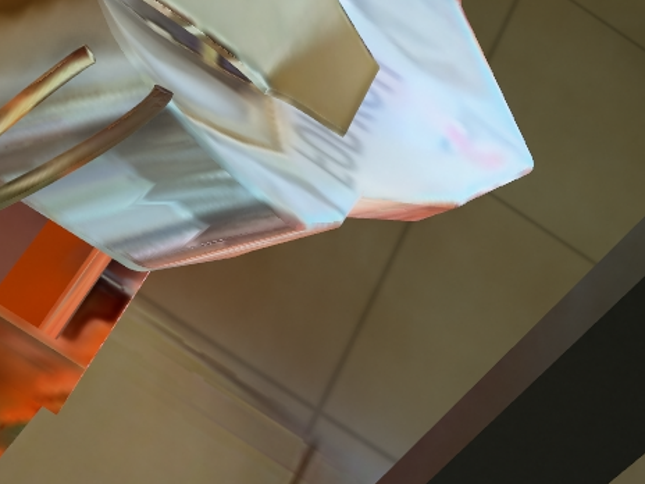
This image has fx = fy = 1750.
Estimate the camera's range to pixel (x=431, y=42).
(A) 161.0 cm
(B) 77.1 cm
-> B
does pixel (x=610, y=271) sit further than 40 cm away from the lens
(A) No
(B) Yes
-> B
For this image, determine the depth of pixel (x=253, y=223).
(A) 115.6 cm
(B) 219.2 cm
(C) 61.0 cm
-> C
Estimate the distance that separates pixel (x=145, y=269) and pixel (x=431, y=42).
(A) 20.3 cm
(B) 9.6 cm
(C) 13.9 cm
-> A
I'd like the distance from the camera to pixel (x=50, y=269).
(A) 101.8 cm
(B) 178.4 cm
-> A
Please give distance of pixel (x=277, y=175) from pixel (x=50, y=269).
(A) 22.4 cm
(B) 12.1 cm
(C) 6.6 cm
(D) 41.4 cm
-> D
